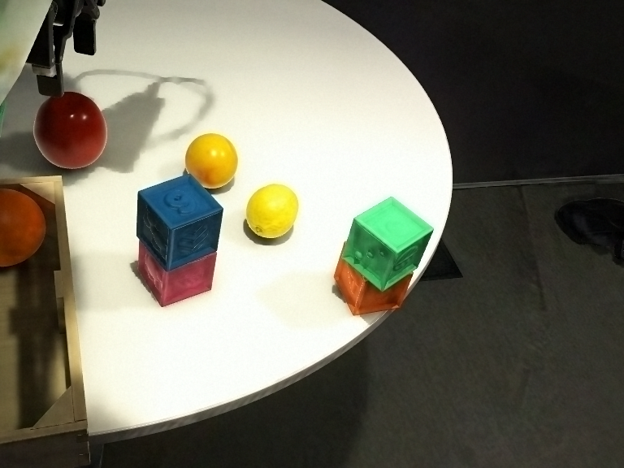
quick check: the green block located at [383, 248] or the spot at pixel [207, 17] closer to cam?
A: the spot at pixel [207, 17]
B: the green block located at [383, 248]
B

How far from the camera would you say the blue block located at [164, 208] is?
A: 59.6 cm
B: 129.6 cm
A

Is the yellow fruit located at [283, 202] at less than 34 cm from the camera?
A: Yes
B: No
B

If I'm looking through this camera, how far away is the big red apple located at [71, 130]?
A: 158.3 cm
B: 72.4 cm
B

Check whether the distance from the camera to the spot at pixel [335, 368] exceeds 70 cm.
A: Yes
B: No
A

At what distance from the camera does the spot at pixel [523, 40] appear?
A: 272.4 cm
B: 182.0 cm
B

